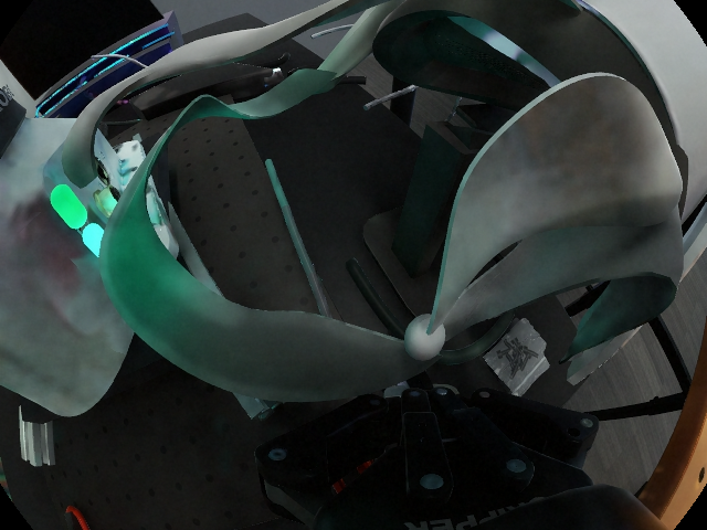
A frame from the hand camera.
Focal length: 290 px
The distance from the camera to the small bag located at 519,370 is 0.156 meters.
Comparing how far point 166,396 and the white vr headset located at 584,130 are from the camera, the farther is point 166,396.
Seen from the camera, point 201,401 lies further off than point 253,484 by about 0.021 meters.
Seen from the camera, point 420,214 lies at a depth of 0.149 meters.
